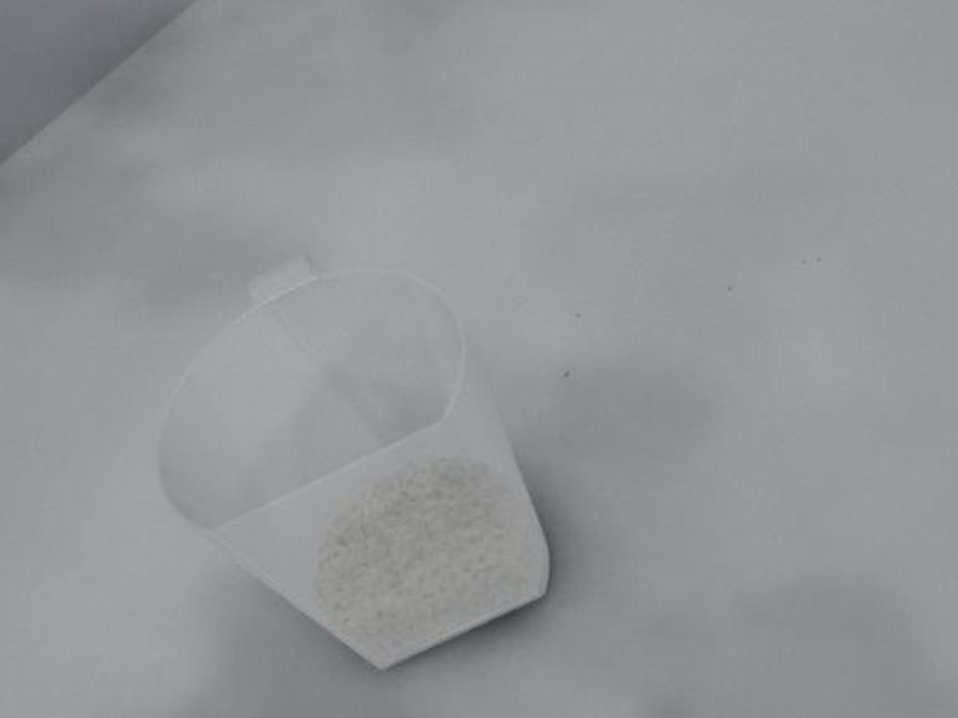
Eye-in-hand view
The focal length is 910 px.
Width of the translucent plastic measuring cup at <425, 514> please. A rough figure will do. Approx. 0.07 meters
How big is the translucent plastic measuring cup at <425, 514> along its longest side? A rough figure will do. Approx. 0.10 meters
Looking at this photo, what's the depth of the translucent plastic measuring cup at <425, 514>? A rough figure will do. Approx. 0.19 meters
